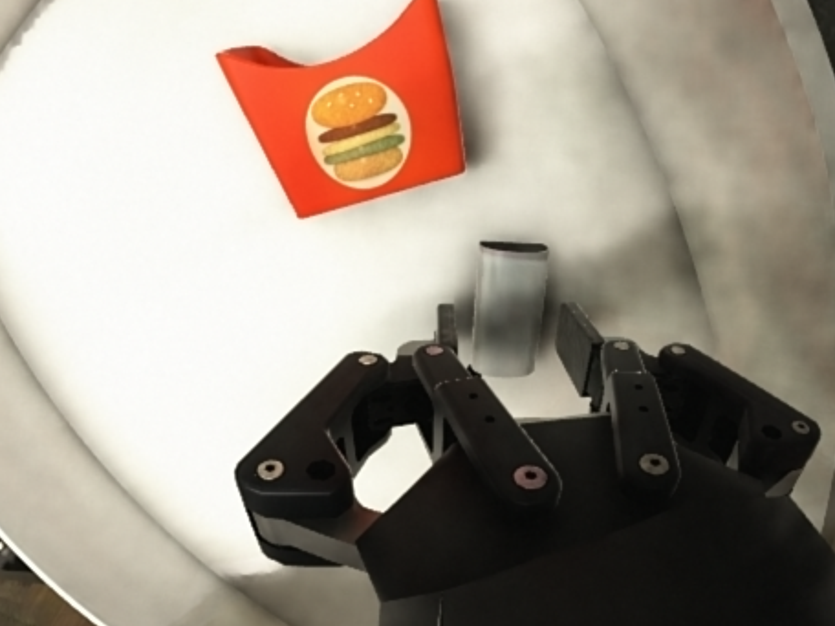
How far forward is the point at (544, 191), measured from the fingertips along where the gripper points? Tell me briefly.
Around 0.9 centimetres to go.
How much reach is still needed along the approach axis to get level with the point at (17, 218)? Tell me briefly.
Still 0.8 centimetres.
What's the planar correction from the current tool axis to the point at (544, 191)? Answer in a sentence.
To center the point at (544, 191) on the tool axis, the gripper moves 1.5 centimetres to the right and 5.2 centimetres up.
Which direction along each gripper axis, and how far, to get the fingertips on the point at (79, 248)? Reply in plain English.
About 20.6 centimetres to the left, 2.9 centimetres up and 0.8 centimetres forward.
